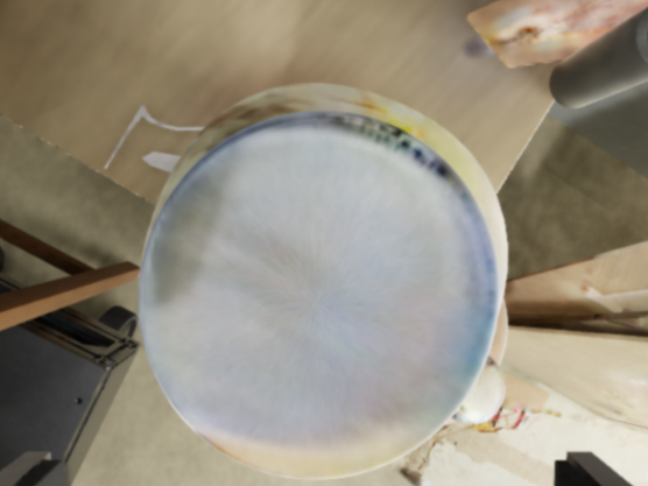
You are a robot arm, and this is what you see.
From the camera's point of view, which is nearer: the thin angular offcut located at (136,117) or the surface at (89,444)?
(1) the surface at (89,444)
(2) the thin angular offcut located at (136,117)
(2) the thin angular offcut located at (136,117)
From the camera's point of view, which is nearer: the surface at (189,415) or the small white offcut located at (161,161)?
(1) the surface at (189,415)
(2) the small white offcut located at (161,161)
(1) the surface at (189,415)
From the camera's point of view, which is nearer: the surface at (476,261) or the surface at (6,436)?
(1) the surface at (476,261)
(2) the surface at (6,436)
(1) the surface at (476,261)
